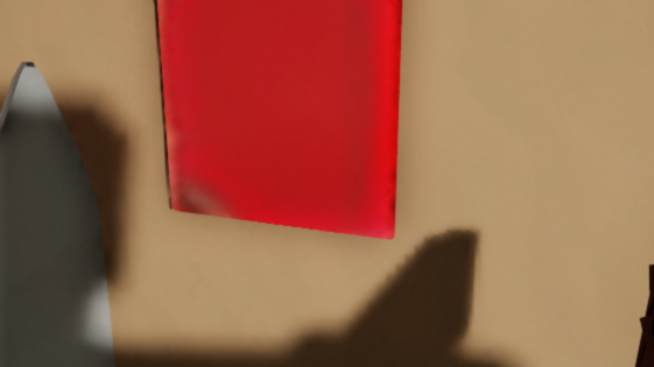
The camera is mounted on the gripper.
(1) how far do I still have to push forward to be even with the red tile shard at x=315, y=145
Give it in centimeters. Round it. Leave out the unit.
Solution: 4
